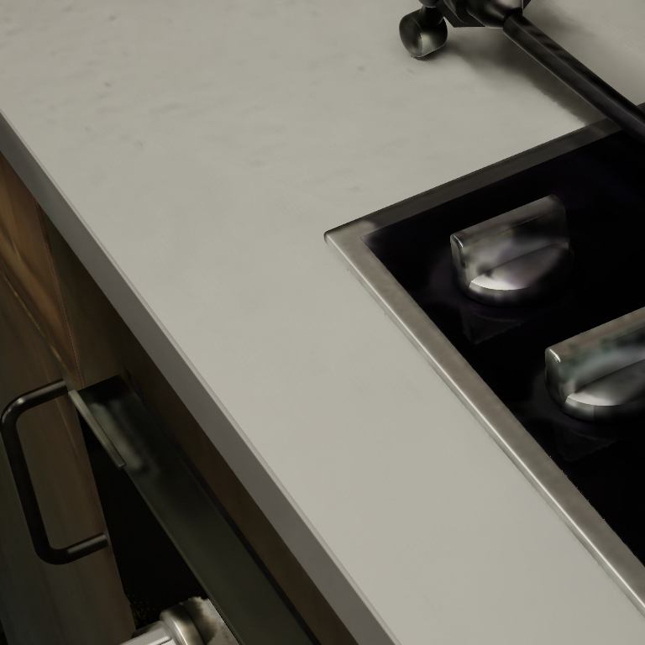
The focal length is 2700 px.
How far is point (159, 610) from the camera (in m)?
1.15
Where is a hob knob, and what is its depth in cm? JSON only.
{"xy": [631, 359], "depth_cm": 88.1}
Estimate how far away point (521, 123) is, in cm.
102.2
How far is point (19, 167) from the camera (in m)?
1.08
